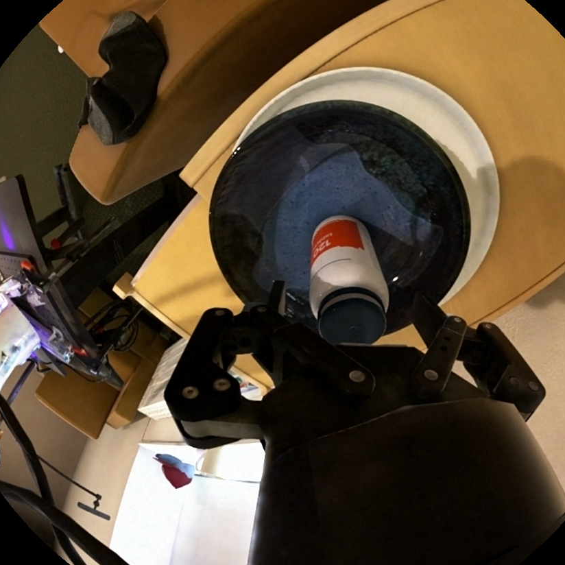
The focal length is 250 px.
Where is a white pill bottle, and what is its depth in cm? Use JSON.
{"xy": [345, 280], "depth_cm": 13.7}
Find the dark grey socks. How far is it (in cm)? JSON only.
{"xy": [114, 121], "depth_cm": 17.8}
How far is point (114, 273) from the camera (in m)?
1.275
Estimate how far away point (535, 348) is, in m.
0.264
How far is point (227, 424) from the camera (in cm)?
6.4
